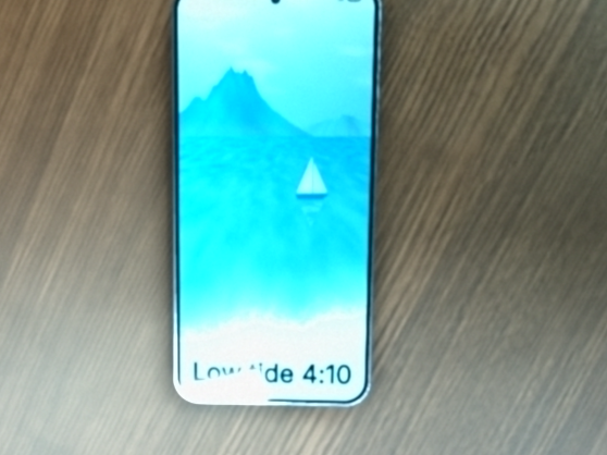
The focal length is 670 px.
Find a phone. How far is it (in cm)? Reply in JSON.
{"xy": [282, 95], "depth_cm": 23.1}
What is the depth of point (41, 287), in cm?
25.0
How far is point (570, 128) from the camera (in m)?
0.238
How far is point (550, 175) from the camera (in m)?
0.240
